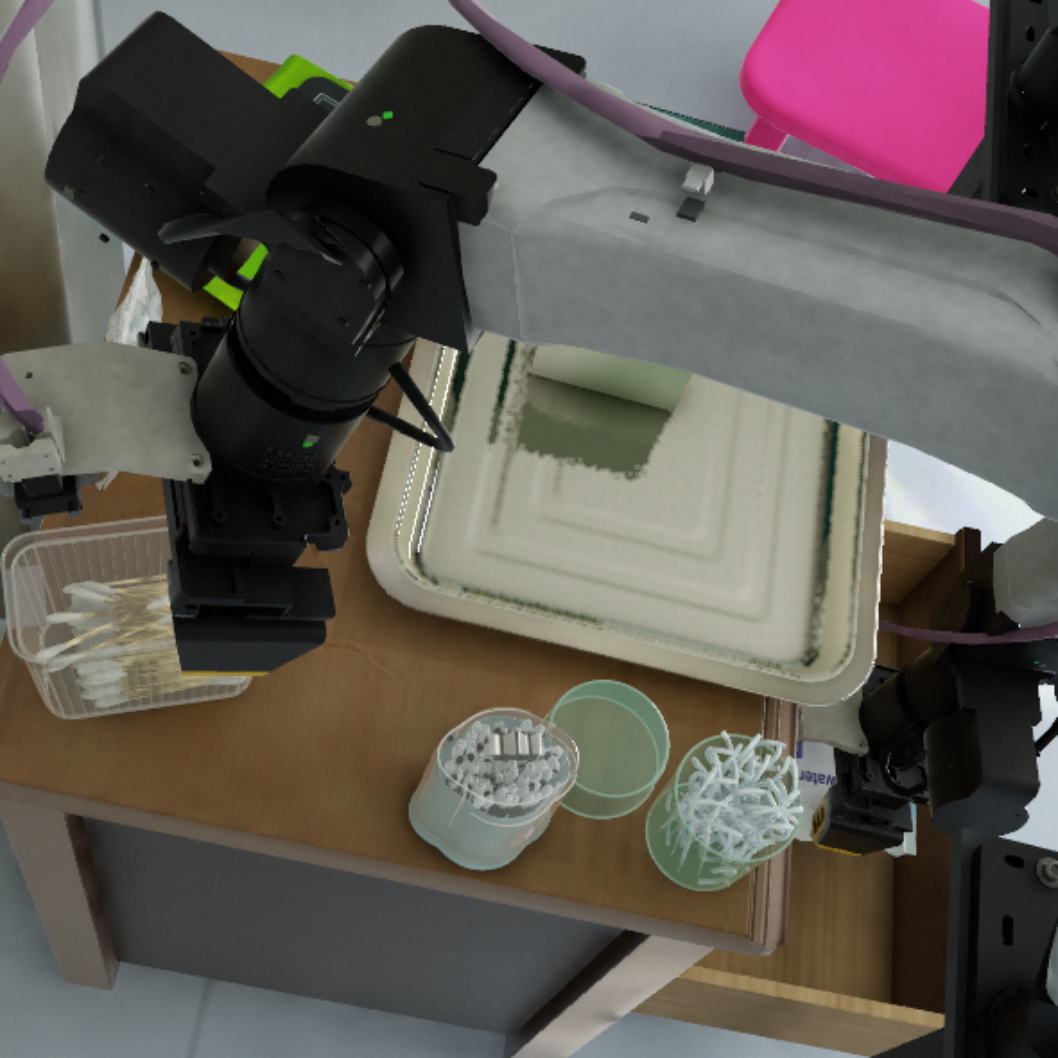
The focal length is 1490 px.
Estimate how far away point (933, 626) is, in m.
0.928
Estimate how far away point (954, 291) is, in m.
0.353
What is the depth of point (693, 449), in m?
0.829
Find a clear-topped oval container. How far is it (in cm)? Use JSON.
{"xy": [499, 798], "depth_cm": 63.1}
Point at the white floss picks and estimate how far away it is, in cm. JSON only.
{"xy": [736, 815], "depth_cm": 66.8}
